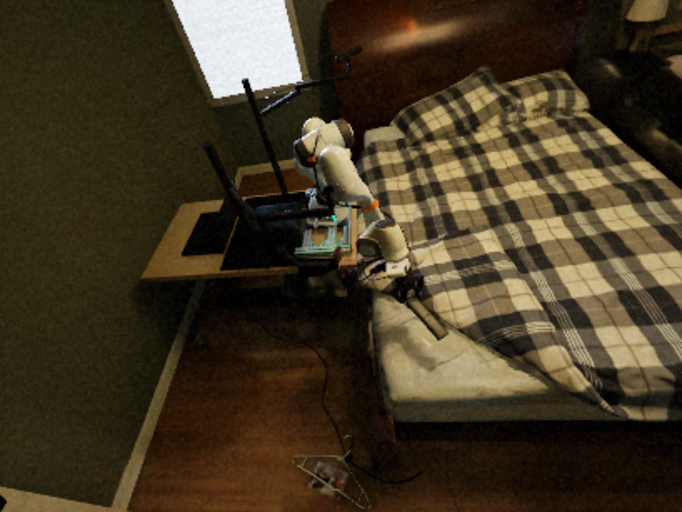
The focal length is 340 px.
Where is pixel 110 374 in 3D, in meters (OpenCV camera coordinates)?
(-1.186, 0.604, 1.679)

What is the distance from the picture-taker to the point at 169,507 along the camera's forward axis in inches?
65.79

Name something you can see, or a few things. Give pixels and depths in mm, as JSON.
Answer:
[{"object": "plaid duvet", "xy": [652, 317], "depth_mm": 1286}, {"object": "plaid pillow", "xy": [464, 100], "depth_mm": 2301}]

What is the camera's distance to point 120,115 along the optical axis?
6.228 ft

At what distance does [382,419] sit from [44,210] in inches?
65.96

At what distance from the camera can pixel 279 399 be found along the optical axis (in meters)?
1.949

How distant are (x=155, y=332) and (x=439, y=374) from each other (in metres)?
1.688

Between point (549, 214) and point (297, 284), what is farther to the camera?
point (297, 284)

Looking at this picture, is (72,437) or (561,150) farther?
(561,150)

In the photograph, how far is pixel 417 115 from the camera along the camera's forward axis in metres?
2.347

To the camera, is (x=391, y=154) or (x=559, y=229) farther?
(x=391, y=154)

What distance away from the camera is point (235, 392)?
2013 mm

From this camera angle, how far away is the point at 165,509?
166.8 cm

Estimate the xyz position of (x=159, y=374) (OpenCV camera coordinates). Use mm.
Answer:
(-1129, 727, 2038)

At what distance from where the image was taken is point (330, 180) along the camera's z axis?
111.6cm

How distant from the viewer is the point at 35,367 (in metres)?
1.314

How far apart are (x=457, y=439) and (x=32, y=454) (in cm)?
172.5

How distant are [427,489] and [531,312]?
944 millimetres
